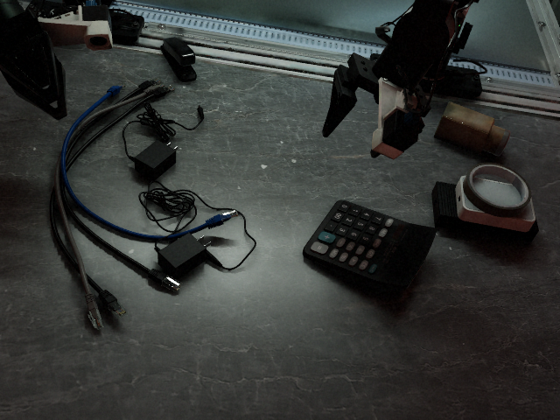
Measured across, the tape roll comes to 9.0 centimetres.
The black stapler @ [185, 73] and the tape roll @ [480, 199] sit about 51.4 centimetres from each other.
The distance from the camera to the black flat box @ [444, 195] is 89.6 centimetres.
